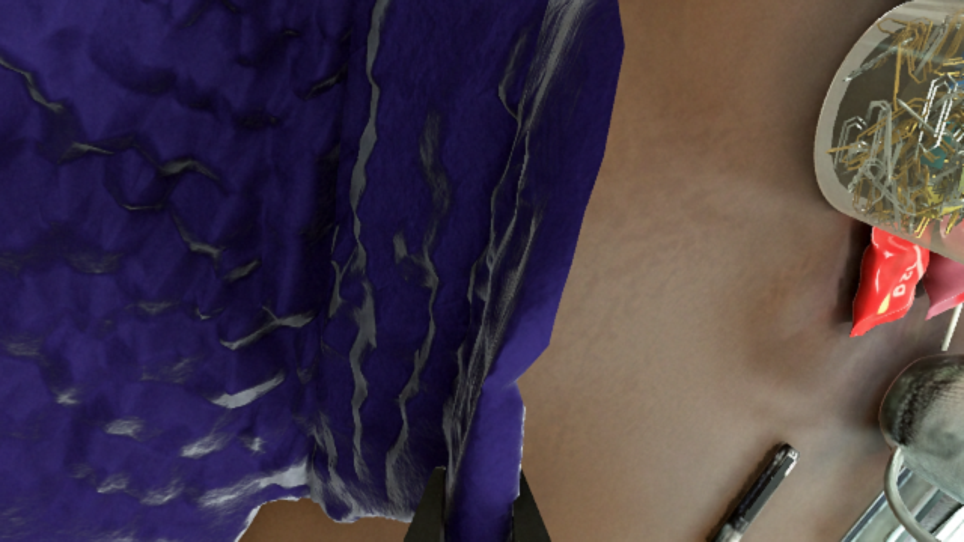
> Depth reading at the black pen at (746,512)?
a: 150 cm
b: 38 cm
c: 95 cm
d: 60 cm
b
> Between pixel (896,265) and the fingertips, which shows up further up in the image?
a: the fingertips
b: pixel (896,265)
b
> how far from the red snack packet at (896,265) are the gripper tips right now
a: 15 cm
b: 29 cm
b
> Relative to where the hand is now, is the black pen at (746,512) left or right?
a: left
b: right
b
